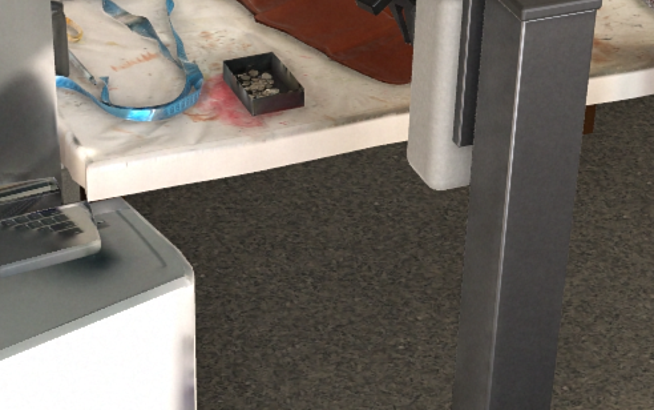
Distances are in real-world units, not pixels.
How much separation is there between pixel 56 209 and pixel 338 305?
1226 millimetres

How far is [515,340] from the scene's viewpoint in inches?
104.77

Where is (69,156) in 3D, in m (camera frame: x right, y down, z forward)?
(-0.364, -0.069, 2.918)

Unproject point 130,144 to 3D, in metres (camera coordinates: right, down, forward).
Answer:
(-0.276, -0.085, 2.898)

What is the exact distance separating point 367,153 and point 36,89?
5.596 feet

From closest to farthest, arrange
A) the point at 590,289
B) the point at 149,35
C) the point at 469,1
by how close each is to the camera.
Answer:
the point at 469,1 < the point at 149,35 < the point at 590,289

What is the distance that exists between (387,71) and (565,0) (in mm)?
706

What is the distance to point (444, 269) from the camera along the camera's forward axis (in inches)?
162.26

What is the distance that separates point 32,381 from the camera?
8.721 feet

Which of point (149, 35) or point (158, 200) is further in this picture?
point (158, 200)

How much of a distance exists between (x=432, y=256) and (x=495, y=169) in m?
1.623

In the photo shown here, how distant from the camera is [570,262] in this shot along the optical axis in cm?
415.6

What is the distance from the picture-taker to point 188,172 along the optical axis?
2915 millimetres

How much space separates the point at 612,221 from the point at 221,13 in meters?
1.336

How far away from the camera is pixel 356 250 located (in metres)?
4.170

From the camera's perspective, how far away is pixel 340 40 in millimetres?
3166

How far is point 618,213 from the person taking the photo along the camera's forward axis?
4.320 meters

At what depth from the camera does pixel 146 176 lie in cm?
289.2

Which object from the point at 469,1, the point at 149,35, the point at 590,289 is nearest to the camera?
the point at 469,1

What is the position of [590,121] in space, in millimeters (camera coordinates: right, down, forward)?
(589, -186, 4585)

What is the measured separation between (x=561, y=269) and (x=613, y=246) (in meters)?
1.607

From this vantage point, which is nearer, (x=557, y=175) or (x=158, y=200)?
(x=557, y=175)
